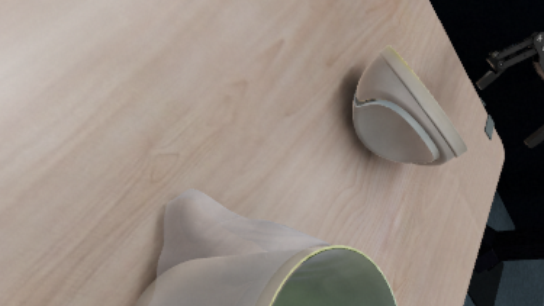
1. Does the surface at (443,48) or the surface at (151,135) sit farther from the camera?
the surface at (443,48)
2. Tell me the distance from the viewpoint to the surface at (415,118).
0.463 m
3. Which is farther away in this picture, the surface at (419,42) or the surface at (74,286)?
the surface at (419,42)
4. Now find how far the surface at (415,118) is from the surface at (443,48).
0.318 m
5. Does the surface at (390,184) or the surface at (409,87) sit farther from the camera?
the surface at (390,184)
